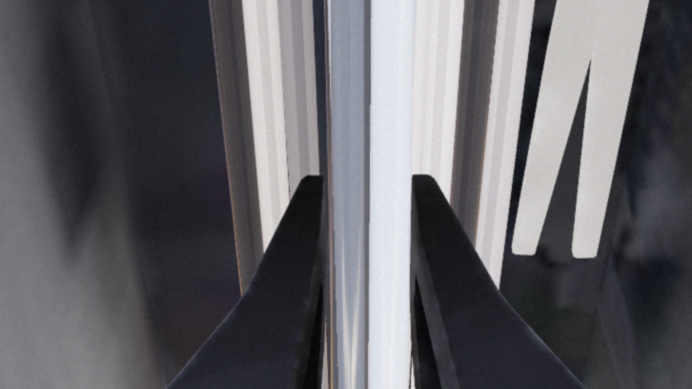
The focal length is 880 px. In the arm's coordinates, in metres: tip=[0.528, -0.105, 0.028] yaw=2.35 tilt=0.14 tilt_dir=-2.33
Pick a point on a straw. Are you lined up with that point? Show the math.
Straw: pixel (384, 26)
Spot straight below the gripper: (366, 108)
Error right in the picture ≈ 0.002 m
Error up in the picture ≈ 0.029 m
Picture right, in the arm's axes = (cos(yaw), sin(yaw)) = (cos(2.35), sin(2.35)) = (-0.703, 0.711)
Picture up, in the arm's axes = (-sin(yaw), cos(yaw)) = (-0.711, -0.703)
Move = error right * picture right + error up * picture up = 0.002 * (-0.703, 0.711) + 0.029 * (-0.711, -0.703) = (-0.022, -0.019) m
Target = tip + move = (0.528, -0.105) + (-0.022, -0.019) = (0.506, -0.124) m
Length of the move = sqrt((-0.022)^2 + (-0.019)^2) = 0.029 m
Lined up (within 0.02 m)? 0.029 >= 0.02, so no
